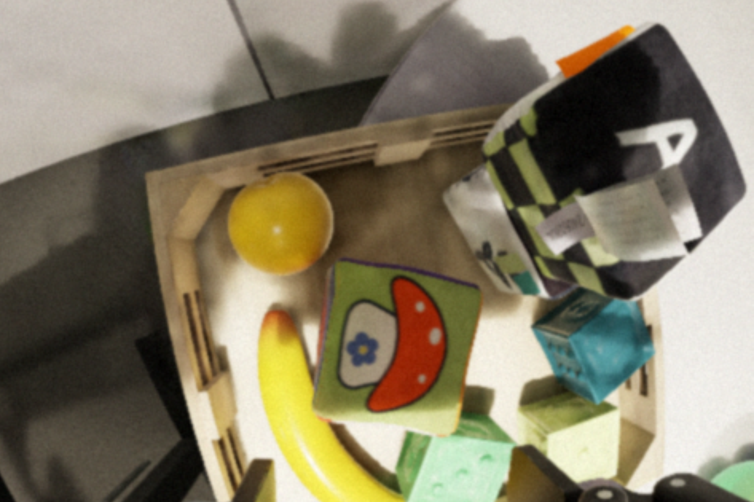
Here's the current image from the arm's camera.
Query: Which way is the spot at pixel (400, 98), left or right of the gripper jaws? Answer in a sentence.
Result: With the gripper as reference, the spot at pixel (400, 98) sits to the right.
Query: How much must you move, and which ways, to put your fingers on the yellow orange fruit? A rough figure will do. Answer in a sentence.
Result: From the current fingertip position, the yellow orange fruit is reached by moving 2 inches to the left, 4 inches up and 3 inches forward.
Query: Which way should the end effector shift to line up with the blue block seen at (608, 345), left or right? Answer in a sentence.
Result: With the gripper as reference, the blue block seen at (608, 345) sits to the right.
Query: From fingertips to the spot at pixel (161, 225), what's the distance? A rough figure will do. Answer in a sentence.
Result: The spot at pixel (161, 225) sits 7 inches from the gripper's fingertips.
